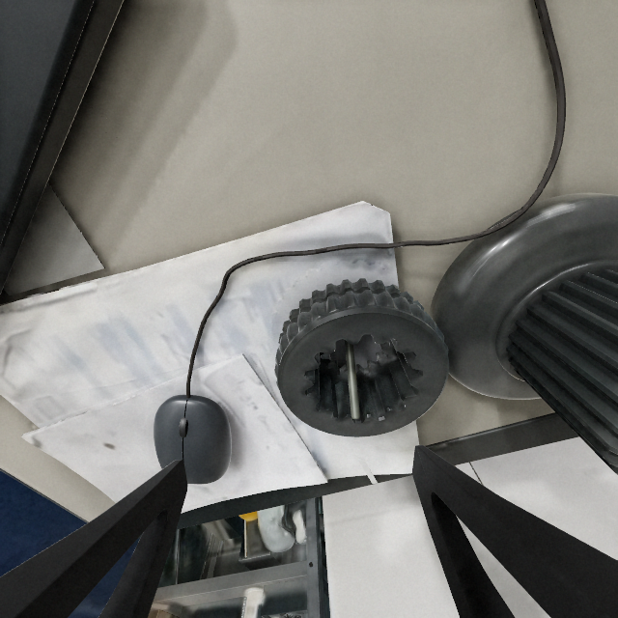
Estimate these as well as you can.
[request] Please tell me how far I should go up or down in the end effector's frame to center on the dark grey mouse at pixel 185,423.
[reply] For the arm to point straight at the dark grey mouse at pixel 185,423, its up/down shift in the end effector's frame is 42 millimeters down.
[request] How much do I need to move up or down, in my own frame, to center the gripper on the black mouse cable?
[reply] To line the gripper up with the black mouse cable in its own frame, it must move 142 millimeters up.
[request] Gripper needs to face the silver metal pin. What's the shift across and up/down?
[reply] Pointing the fingers straight at the silver metal pin calls for a shift of 30 millimeters to the right and 1 millimeter up.
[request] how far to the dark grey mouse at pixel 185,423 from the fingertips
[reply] The gap from the gripper tips to the dark grey mouse at pixel 185,423 is around 119 millimeters.
